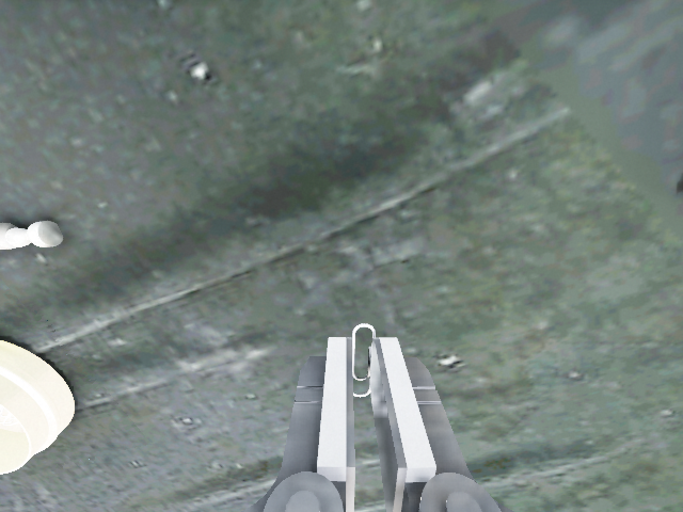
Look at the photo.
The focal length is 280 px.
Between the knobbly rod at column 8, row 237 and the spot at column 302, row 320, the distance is 4.9 in.
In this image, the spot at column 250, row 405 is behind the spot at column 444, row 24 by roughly 2.7 in.
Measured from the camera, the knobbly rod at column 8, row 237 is 4.6 in away.
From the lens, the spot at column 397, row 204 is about 4.6 in away.
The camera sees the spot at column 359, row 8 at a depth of 3.7 in.
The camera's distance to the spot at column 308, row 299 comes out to 5.3 in.
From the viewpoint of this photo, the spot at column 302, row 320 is 5.5 in away.
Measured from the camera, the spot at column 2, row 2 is 3.7 in away.
